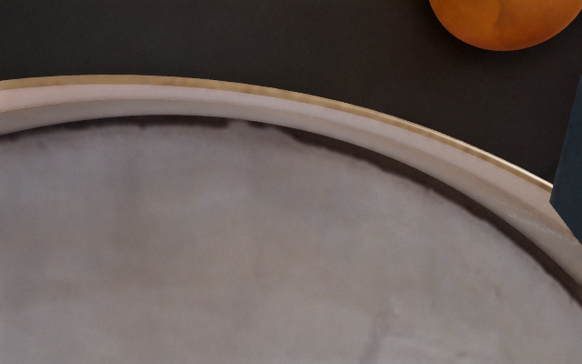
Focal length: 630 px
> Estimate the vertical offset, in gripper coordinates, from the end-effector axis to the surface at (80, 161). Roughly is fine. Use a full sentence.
The TCP, moving up or down in the end effector's frame to center on the surface at (80, 161), needs to go 4 centimetres down.
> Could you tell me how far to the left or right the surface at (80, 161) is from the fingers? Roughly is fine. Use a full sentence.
In the left-right direction, the surface at (80, 161) is displaced from the claw by 5 centimetres to the left.
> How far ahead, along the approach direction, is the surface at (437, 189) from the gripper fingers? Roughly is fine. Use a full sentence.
Depth-wise, along the approach, the surface at (437, 189) lies in front of the fingers by 8 centimetres.
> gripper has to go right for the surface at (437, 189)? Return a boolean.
True
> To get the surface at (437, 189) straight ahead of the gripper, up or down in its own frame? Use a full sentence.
In the gripper's frame, the vertical direction toward the surface at (437, 189) is down.
